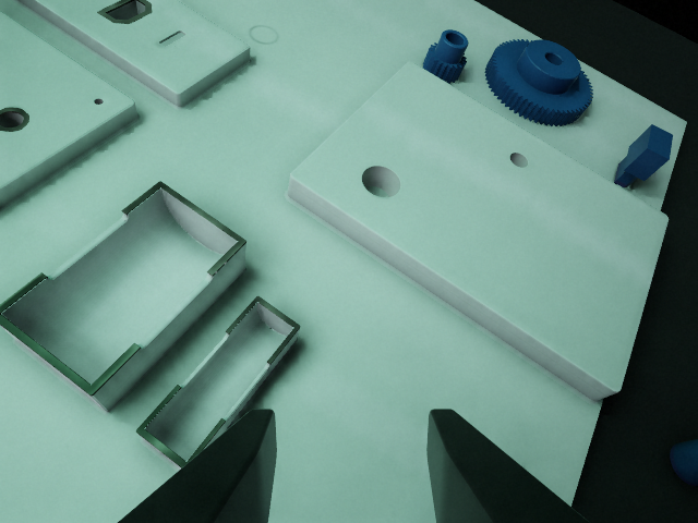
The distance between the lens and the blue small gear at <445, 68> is 10.0 inches.
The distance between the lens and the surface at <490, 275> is 7.3 inches.
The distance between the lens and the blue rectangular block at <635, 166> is 9.3 inches.
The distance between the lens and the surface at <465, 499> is 2.4 inches.
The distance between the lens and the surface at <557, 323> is 7.1 inches.
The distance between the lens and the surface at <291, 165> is 8.3 inches.
